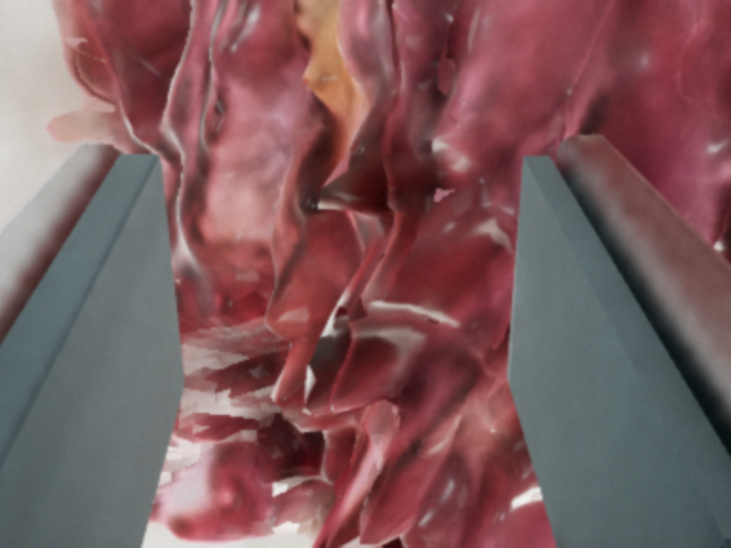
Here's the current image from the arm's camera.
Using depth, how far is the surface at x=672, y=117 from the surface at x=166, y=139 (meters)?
Straight line: 0.070m.
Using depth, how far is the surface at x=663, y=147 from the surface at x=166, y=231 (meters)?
Straight line: 0.055m.
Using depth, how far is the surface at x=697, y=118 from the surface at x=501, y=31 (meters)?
Straight line: 0.025m.
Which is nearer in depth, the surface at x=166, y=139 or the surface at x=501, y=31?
The closer one is the surface at x=501, y=31.
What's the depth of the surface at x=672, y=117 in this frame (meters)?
Looks like 0.101m.
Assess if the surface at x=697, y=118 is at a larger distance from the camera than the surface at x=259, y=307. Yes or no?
no
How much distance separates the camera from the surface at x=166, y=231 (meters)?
Roughly 0.074m.
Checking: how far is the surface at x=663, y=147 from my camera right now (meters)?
Depth: 0.100m.
